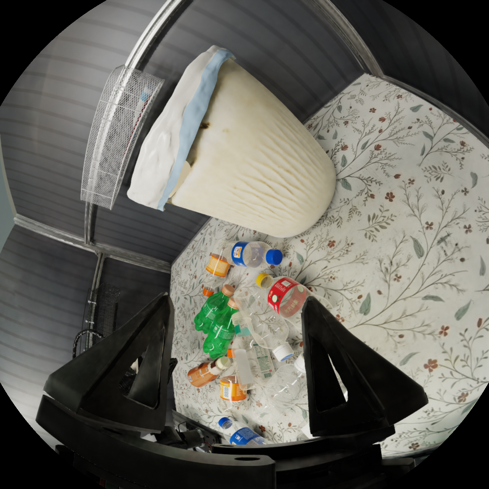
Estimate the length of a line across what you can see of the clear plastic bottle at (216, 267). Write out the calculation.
True size ≈ 14.4 cm
Endpoints: (208, 290), (227, 240)
Size in pixels = √((227 - 208)² + (290 - 240)²) = 53 px
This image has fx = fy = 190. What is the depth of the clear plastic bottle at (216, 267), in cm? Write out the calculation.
Depth = focal length · true size / size in pixels = 190 · 14.4 / 53 = 51.6 cm
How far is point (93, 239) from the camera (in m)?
0.73
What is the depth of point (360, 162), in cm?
28.8
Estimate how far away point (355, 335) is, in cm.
22.8
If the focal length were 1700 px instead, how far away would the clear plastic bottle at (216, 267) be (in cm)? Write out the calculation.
Depth = focal length · true size / size in pixels = 1700 · 14.4 / 53 = 461.9 cm
